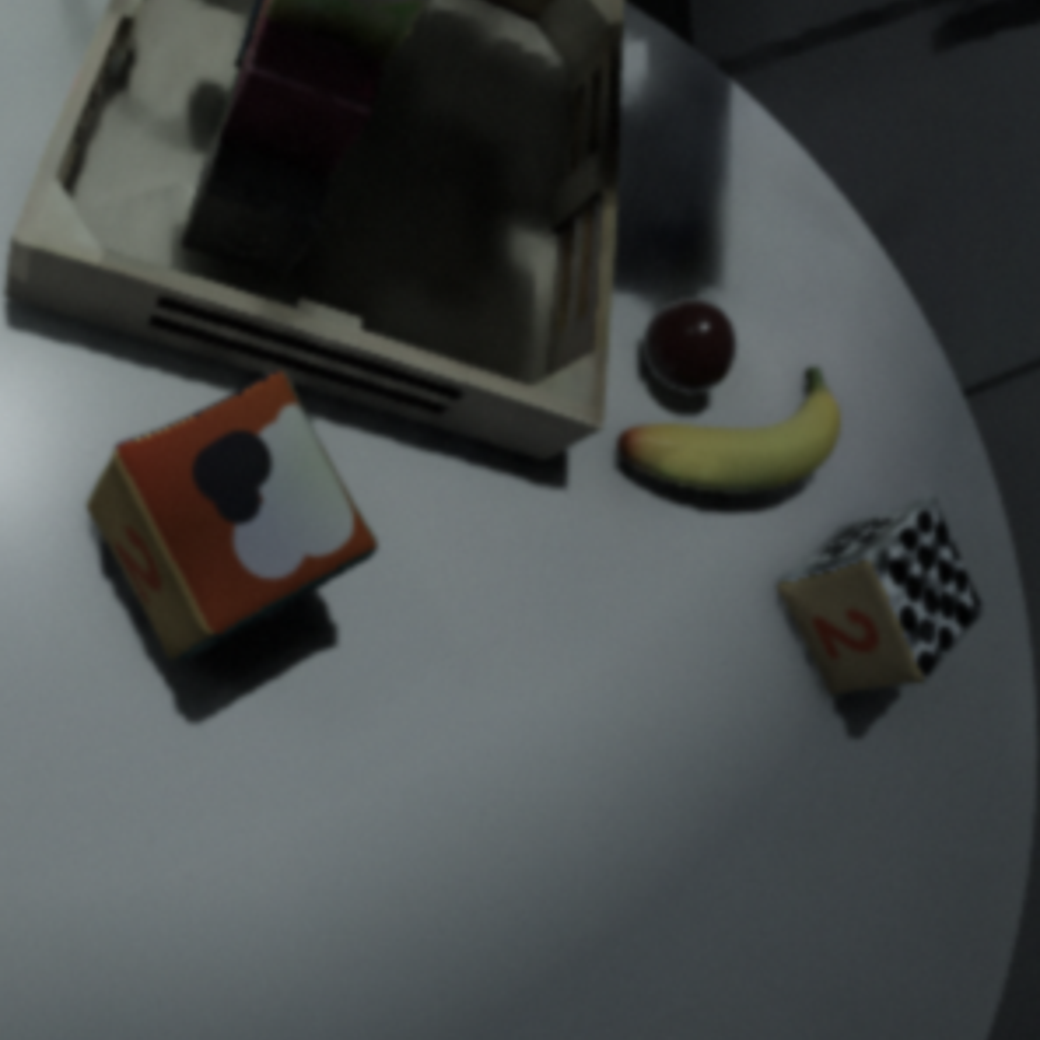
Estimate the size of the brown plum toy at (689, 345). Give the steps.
Actual size: about 5.1 cm
Endpoints: (689, 298), (689, 391)
Apparent size = 391 - 298 = 93 px
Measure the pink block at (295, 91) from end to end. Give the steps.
Actual size: about 5.7 cm
Endpoints: (238, 71), (370, 117)
Apparent size = sqrt((370 - 238)^2 + (117 - 71)^2) = 140 px
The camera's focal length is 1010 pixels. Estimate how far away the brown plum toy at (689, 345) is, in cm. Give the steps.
Distance from the camera = focal length * actual size / apparent size = 1010 * 5.1 / 93 = 55.4 cm
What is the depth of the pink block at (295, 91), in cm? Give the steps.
Distance from the camera = focal length * actual size / apparent size = 1010 * 5.7 / 140 = 41.1 cm
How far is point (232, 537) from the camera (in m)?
0.35
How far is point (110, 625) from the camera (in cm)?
40.8
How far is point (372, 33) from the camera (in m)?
0.39
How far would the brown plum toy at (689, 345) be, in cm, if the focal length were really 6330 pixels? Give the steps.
Distance from the camera = focal length * actual size / apparent size = 6330 * 5.1 / 93 = 347.1 cm
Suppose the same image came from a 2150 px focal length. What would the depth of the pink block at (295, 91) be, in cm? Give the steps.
Distance from the camera = focal length * actual size / apparent size = 2150 * 5.7 / 140 = 87.5 cm
